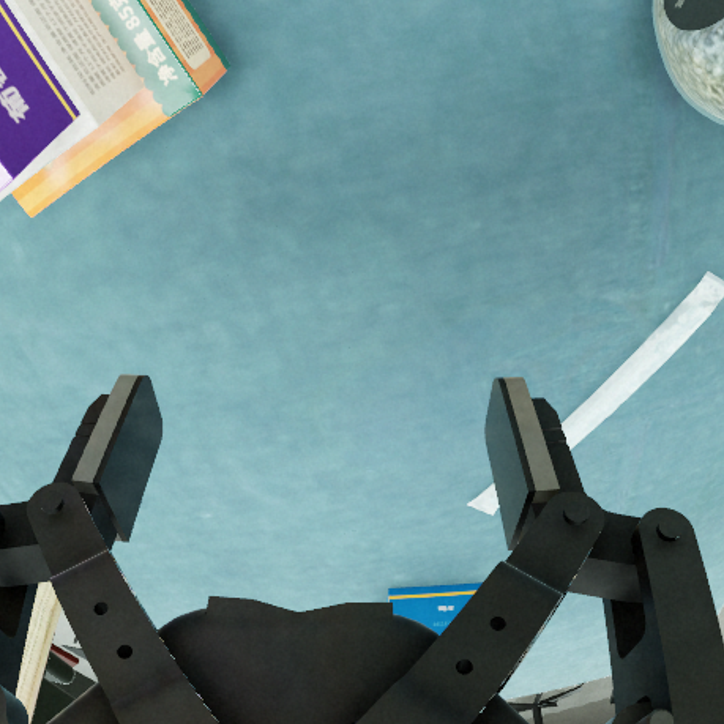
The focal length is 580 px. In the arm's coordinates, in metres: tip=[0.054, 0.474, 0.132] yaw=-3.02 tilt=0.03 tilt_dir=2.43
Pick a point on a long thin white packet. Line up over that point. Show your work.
Long thin white packet: pixel (683, 320)
Spot straight below the gripper: (331, 187)
Error right in the picture ~ 0.194 m
Error up in the picture ~ -0.071 m
Picture right, in the arm's axes = (cos(yaw), sin(yaw)) = (cos(-3.02), sin(-3.02)) = (-0.993, -0.121)
Picture up, in the arm's axes = (-sin(yaw), cos(yaw)) = (0.121, -0.993)
Move = error right * picture right + error up * picture up = 0.194 * (-0.993, -0.121) + (-0.071) * (0.121, -0.993) = (-0.201, 0.047) m
Target = tip + move = (0.054, 0.474) + (-0.201, 0.047) = (-0.147, 0.521) m
Length of the move = sqrt((-0.201)**2 + 0.047**2) = 0.206 m
Lined up already (within 0.02 m)? 0.206 >= 0.02, so no
